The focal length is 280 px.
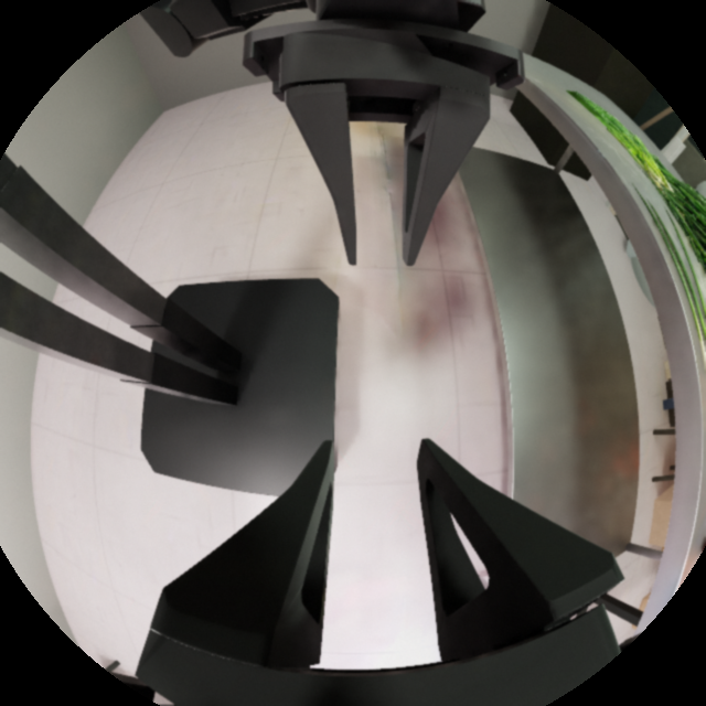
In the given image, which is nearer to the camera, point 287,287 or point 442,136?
point 442,136

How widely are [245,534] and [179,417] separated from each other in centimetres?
80.3

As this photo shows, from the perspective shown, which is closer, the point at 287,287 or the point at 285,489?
the point at 285,489

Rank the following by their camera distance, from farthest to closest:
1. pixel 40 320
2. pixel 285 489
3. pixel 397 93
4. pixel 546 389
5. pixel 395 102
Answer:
pixel 546 389 → pixel 285 489 → pixel 40 320 → pixel 395 102 → pixel 397 93

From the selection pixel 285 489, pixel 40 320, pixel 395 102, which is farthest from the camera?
pixel 285 489

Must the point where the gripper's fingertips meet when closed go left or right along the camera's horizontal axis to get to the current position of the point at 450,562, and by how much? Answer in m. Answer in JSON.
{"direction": "right", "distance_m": 0.022}

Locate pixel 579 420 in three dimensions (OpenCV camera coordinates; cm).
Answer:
(73.9, 22.1, 67.2)

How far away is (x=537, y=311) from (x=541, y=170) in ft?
3.050

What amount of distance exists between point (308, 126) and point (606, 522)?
4.145 feet

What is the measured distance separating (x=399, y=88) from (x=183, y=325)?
494mm

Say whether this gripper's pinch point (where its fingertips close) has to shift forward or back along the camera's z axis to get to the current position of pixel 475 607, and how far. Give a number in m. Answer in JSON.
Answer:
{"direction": "back", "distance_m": 0.059}

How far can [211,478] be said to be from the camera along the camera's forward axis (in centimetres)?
62.9

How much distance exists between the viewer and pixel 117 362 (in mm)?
272

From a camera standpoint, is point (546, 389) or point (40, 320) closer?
point (40, 320)

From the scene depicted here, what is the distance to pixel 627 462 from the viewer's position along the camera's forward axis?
0.620 m

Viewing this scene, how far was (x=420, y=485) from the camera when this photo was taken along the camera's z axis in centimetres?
9.1

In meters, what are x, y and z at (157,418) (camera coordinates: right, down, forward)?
(-0.584, 0.196, 0.668)

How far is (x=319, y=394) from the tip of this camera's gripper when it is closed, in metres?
0.606

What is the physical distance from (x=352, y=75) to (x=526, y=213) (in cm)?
120.6

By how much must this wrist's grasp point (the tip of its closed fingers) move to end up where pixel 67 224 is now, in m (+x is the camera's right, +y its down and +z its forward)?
(-0.316, -0.175, 0.062)

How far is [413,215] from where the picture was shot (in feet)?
0.337

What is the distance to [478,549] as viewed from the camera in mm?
45

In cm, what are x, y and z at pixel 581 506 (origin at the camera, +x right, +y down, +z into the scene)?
(75.9, 51.0, 59.4)

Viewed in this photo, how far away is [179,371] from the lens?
0.424 metres

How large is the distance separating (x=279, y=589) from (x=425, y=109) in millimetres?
140

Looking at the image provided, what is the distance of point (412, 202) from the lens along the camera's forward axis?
115 millimetres

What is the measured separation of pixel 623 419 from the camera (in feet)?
2.179
